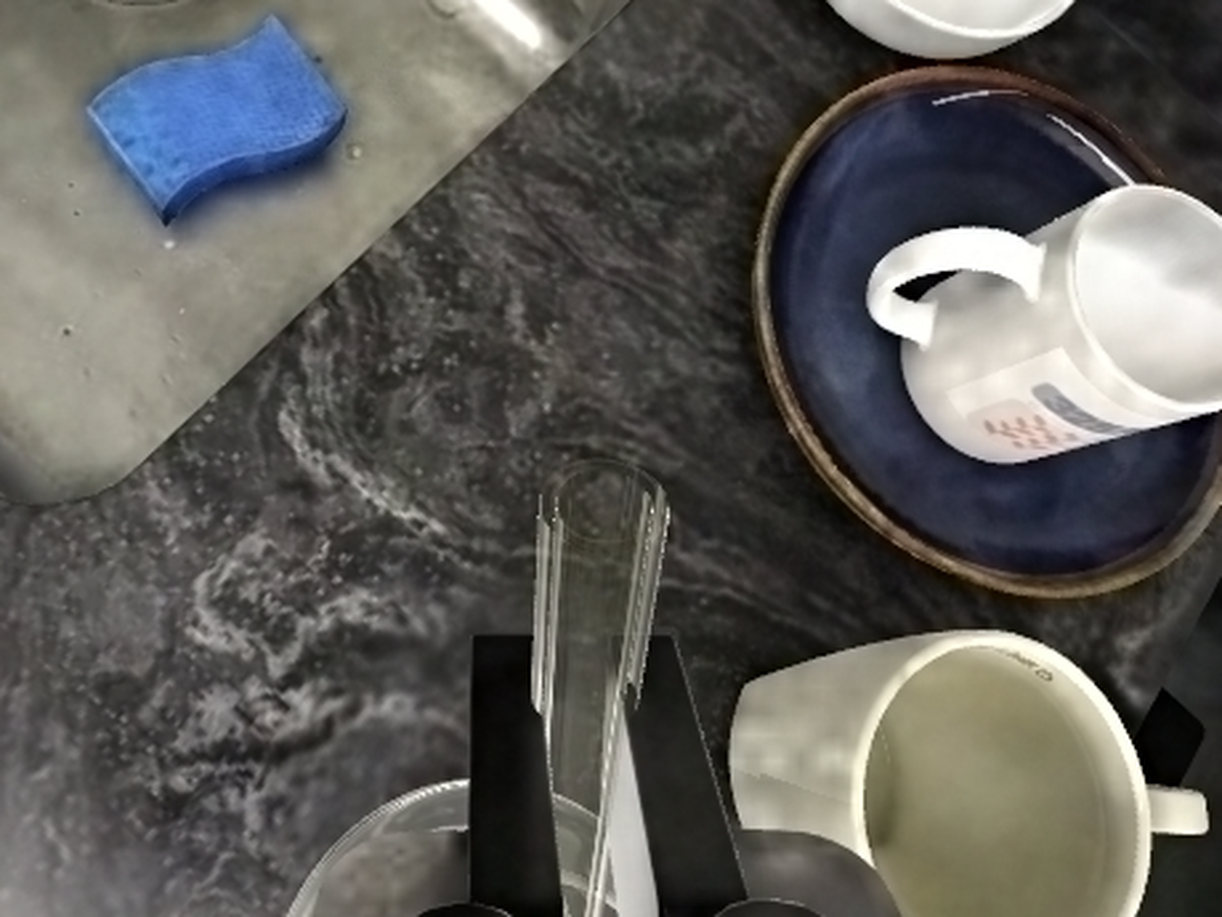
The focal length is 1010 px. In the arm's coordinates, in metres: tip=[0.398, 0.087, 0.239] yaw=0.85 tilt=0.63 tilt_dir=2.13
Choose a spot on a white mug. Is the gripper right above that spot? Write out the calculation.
White mug: at (1114, 306)
Spot straight below the gripper: (369, 667)
Gap right in the picture ~ 0.288 m
Gap up in the picture ~ 0.137 m
Picture right, in the arm's axes = (cos(yaw), sin(yaw)) = (cos(0.85), sin(0.85)) = (0.660, 0.751)
Picture up, in the arm's axes = (-sin(yaw), cos(yaw)) = (-0.751, 0.660)
Move = gap right * picture right + gap up * picture up = 0.288 * (0.660, 0.751) + 0.137 * (-0.751, 0.660) = (0.087, 0.307) m
Target = tip + move = (0.398, 0.087) + (0.087, 0.307) = (0.485, 0.394) m
Distance to move = sqrt(0.087**2 + 0.307**2) = 0.319 m
Lined up (within 0.02 m)? 0.319 >= 0.02, so no
